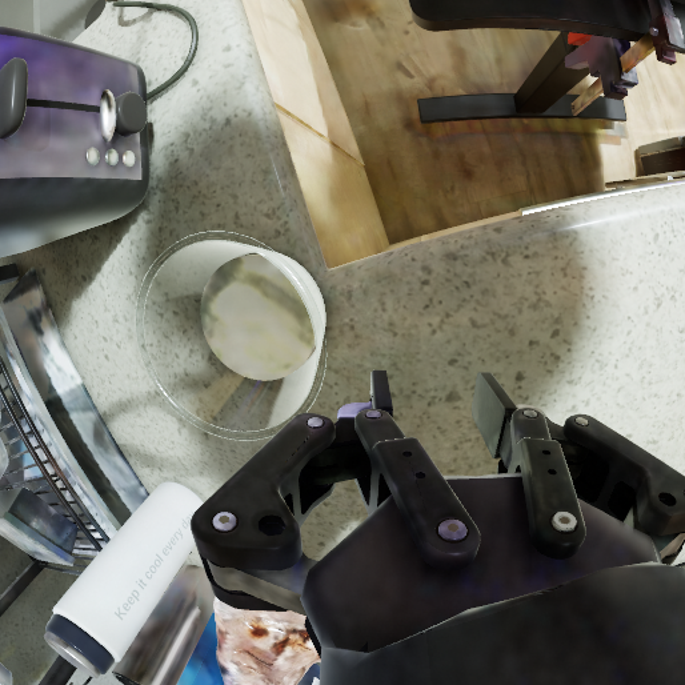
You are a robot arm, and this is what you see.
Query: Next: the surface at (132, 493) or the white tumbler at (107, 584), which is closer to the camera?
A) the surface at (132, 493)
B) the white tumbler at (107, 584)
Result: B
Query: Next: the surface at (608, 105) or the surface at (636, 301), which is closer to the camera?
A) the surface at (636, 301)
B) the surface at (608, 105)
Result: A
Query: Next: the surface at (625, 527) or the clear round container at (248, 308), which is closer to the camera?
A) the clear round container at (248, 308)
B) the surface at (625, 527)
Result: B
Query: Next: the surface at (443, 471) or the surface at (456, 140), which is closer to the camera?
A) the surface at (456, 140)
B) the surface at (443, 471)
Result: B
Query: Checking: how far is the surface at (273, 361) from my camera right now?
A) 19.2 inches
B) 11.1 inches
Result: B
